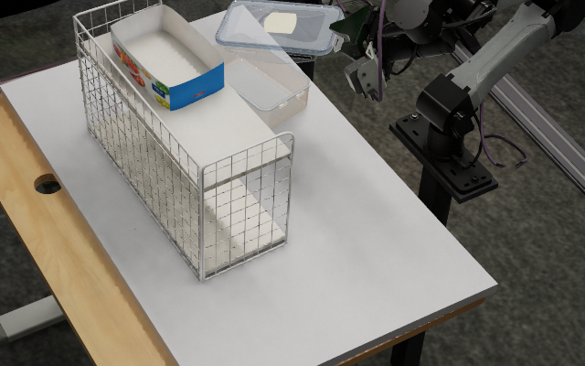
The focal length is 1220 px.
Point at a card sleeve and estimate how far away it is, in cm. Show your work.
Position in the image: (144, 23)
Edge pixels: (139, 84), (195, 28)
Size in pixels = √((195 - 139)² + (84 - 28)²) = 79 px
Actual size ≈ 12.8 cm
Distance from the camera = focal length × actual size / size in pixels = 1220 × 12.8 / 79 = 197.7 cm
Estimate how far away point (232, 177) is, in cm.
175.1
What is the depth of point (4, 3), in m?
3.08
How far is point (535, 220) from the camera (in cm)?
283.3
